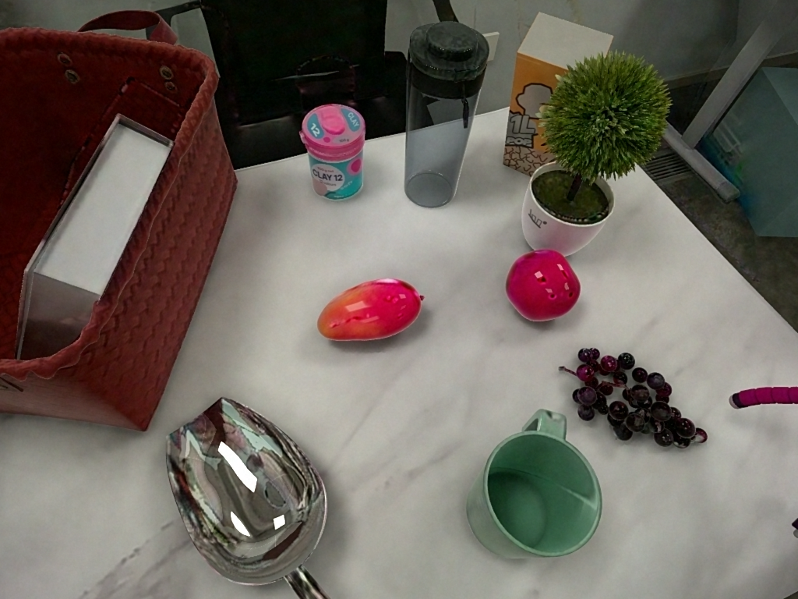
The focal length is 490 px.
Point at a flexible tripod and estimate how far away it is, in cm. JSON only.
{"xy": [785, 393], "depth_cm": 43.4}
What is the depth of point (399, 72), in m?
1.27
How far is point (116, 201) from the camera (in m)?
0.38
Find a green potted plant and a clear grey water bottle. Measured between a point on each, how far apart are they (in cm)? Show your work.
Green potted plant: pixel (589, 113), depth ≈ 44.8 cm
Clear grey water bottle: pixel (435, 127), depth ≈ 53.2 cm
Difference across the image ≈ 13.5 cm
Depth difference = 53.2 - 44.8 = 8.4 cm
Distance = √(difference across the image² + depth difference²) = √(13.5² + 8.4²) = 15.9 cm
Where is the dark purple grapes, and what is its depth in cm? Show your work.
Position in the image: (637, 421)
Opposite edges: (576, 370), (705, 440)
Apparent span = √((705 - 576)² + (440 - 370)²) = 147 px
True span ≈ 14.1 cm
Depth = focal length × true span / apparent span = 490 × 14.1 / 147 = 47.0 cm
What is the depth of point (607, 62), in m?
0.43
